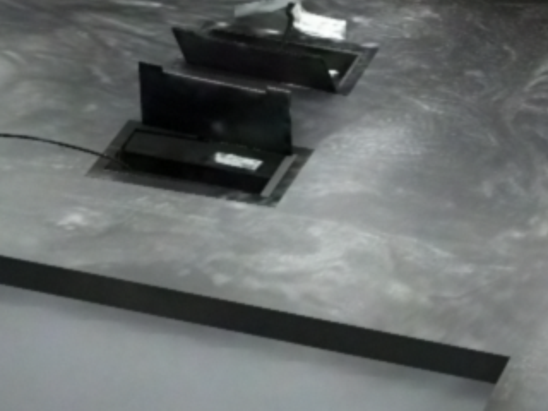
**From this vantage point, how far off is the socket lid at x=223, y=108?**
That's 4.23 meters.

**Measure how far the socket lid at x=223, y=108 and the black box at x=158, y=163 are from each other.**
Around 0.10 meters, point to point.

